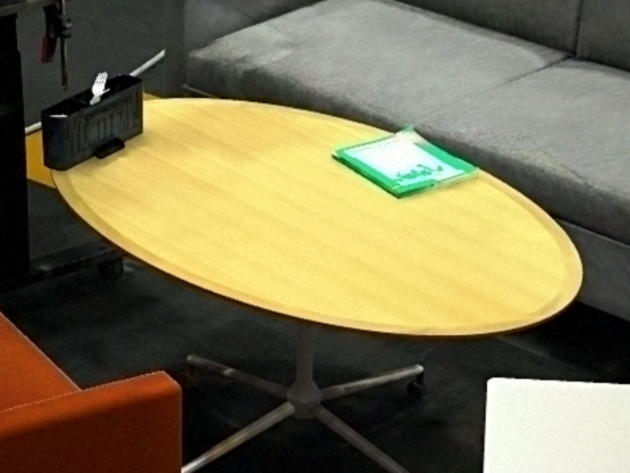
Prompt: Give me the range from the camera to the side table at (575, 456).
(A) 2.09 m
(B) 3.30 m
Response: B

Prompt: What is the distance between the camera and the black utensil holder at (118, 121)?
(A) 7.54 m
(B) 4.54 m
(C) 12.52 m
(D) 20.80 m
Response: B

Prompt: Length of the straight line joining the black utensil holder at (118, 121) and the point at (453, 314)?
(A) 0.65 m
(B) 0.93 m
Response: B

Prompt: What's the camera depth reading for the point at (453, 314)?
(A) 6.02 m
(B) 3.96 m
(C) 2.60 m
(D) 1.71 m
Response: B

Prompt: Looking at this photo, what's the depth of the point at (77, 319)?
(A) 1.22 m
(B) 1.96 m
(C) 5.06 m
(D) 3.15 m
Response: C

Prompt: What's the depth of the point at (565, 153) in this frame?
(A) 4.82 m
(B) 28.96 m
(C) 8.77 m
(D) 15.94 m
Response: A

